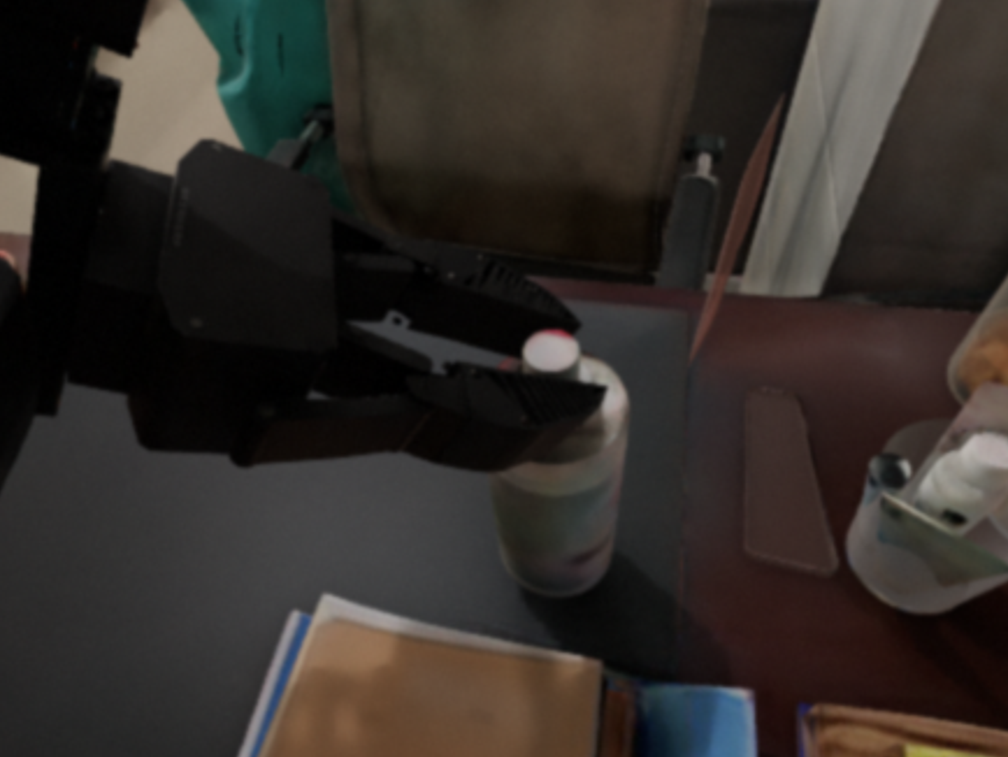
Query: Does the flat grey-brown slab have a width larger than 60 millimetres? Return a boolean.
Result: false
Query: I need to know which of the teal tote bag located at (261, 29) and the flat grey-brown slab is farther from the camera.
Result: The teal tote bag is deeper.
